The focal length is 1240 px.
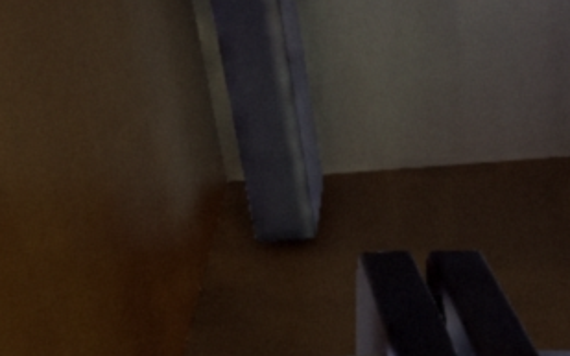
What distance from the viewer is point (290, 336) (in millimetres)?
395

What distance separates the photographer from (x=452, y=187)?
456 mm

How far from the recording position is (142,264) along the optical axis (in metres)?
0.357

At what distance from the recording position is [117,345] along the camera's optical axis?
327 millimetres

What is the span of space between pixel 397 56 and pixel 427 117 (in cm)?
2.7

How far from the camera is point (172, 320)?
1.264ft

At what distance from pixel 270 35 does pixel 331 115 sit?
72mm

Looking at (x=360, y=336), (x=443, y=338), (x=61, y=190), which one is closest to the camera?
(x=443, y=338)

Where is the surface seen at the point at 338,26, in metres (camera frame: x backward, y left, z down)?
(-0.443, -0.019, -0.053)

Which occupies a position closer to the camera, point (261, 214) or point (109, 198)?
point (109, 198)

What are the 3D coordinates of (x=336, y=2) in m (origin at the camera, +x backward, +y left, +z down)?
(-0.439, -0.018, -0.061)

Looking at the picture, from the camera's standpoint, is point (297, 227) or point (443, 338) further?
point (297, 227)

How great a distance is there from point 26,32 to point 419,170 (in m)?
0.223

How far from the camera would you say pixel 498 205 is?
442 millimetres

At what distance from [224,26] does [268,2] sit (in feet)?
0.054

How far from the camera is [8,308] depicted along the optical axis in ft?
0.832

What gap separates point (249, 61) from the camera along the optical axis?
403 mm
